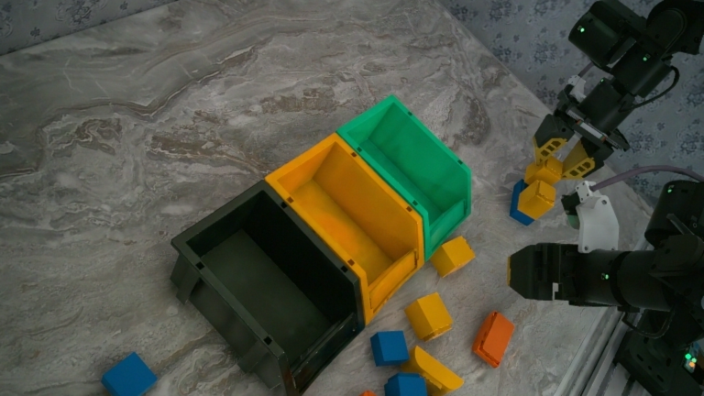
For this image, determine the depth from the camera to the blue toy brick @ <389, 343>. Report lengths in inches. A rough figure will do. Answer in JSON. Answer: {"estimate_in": 25}
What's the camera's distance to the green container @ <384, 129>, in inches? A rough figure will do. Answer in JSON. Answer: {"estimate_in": 31}
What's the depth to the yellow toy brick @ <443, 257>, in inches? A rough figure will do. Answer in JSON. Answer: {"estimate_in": 28}
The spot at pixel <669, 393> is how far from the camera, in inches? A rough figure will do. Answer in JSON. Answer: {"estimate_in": 31}
